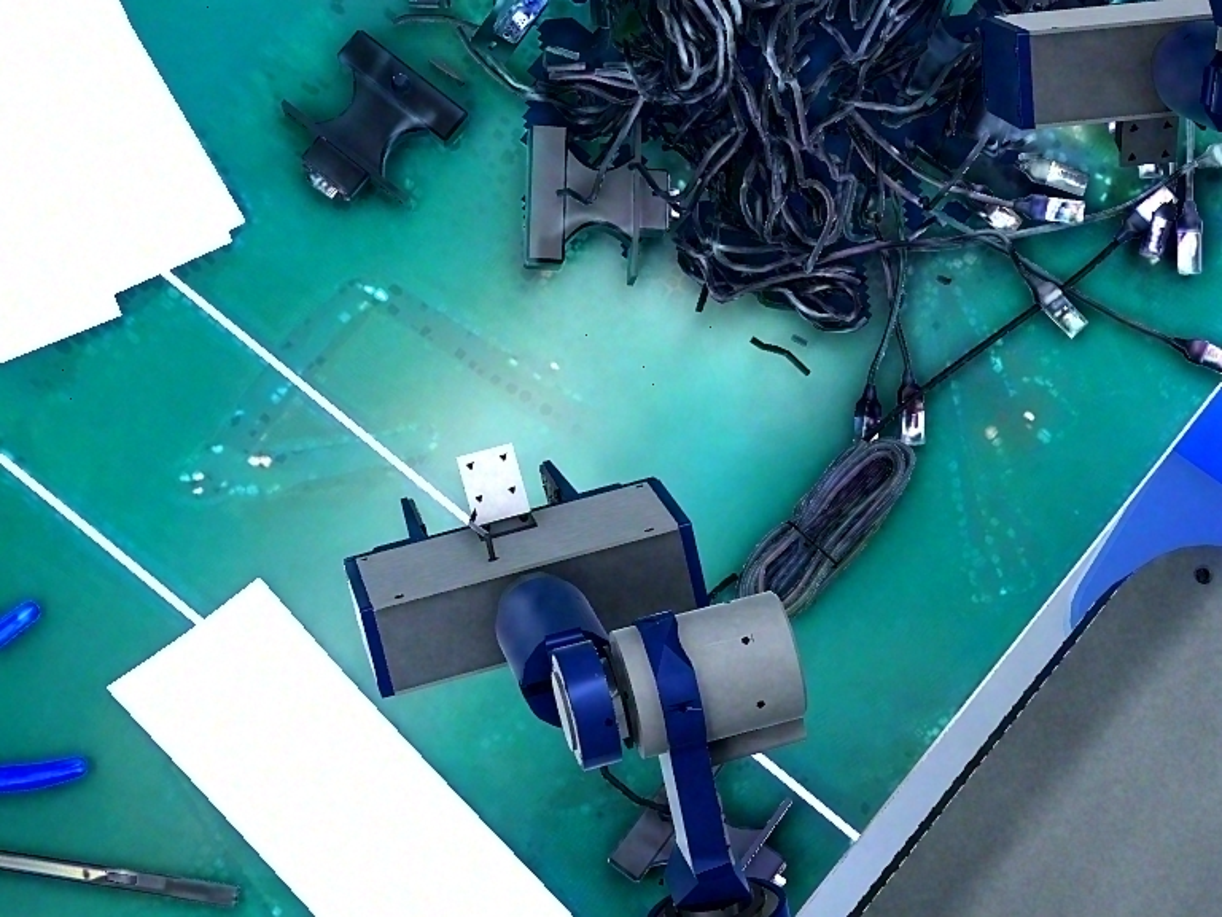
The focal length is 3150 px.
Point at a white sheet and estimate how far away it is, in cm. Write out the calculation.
Location: (404, 827)
Edge pixels: (270, 865), (405, 740)
Span in pixels = sqrt((405 - 270)^2 + (865 - 740)^2) = 184 px
Actual span ≈ 9.3 cm
Distance = focal length * actual span / span in pixels = 3150 * 9.3 / 184 = 159.2 cm
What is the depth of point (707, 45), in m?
1.612
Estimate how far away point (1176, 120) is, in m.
1.477
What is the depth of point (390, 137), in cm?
164.0
